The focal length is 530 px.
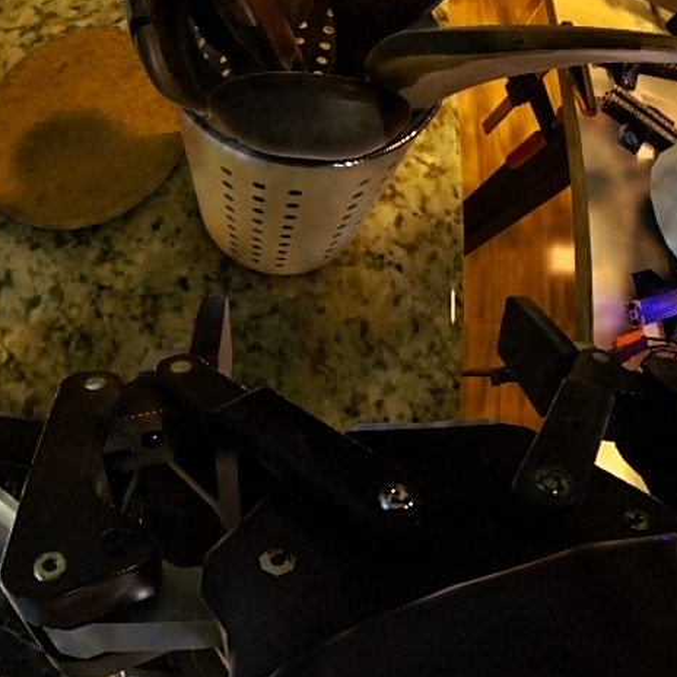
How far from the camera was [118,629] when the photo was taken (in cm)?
6.4

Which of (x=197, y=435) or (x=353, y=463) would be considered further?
(x=197, y=435)

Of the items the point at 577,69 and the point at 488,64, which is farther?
the point at 577,69

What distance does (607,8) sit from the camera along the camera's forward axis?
51.9 centimetres

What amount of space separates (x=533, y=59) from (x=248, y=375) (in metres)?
0.271

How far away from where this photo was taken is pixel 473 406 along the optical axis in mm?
1323

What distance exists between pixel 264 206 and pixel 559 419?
0.576ft

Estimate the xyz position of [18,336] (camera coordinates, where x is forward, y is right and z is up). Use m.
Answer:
(0.325, -0.224, 0.000)

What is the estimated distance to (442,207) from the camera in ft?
1.270

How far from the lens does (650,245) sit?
47.2 centimetres

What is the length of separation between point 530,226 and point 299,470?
1482 mm

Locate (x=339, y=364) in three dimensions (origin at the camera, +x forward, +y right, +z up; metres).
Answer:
(0.360, 0.001, -0.017)

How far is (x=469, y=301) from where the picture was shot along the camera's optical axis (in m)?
1.354

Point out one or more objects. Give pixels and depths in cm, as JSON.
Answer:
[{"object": "round tan cork trivet", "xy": [102, 136], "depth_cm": 33.9}, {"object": "dark cooking spoon", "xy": [318, 102], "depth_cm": 13.2}]

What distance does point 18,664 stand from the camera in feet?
0.867

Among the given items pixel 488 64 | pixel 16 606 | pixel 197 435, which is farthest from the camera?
pixel 488 64

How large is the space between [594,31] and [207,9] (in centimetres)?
17.3

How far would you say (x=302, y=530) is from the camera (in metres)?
0.076
